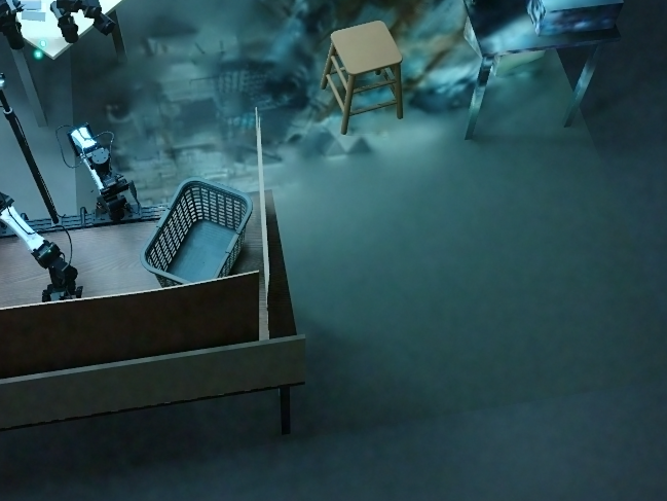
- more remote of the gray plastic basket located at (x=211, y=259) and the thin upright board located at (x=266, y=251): gray plastic basket
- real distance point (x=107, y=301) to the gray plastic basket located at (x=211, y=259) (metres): 0.95
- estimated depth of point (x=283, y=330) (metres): 3.47
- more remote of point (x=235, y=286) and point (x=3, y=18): point (x=3, y=18)
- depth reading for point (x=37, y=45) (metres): 4.14
